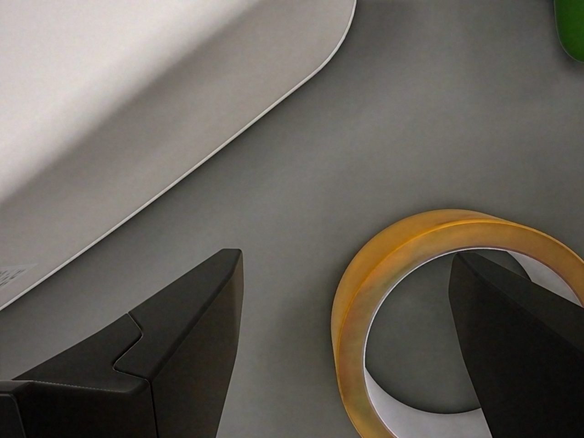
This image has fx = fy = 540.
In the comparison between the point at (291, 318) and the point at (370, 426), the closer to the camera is the point at (370, 426).
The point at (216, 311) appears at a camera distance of 8.6 centimetres.
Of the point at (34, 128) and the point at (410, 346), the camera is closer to the point at (34, 128).
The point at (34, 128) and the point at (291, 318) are 13.0 centimetres apart.
